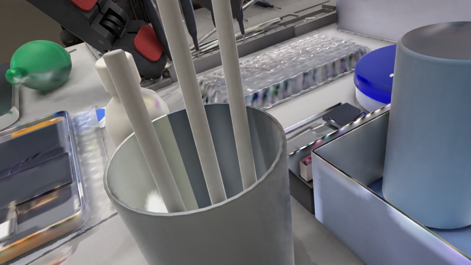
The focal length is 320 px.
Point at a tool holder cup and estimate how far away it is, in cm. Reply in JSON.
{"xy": [211, 178], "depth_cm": 11.4}
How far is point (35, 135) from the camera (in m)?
0.28
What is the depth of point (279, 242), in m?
0.11
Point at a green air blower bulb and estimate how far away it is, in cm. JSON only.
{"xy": [24, 70], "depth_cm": 35.2}
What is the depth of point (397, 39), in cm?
33.3
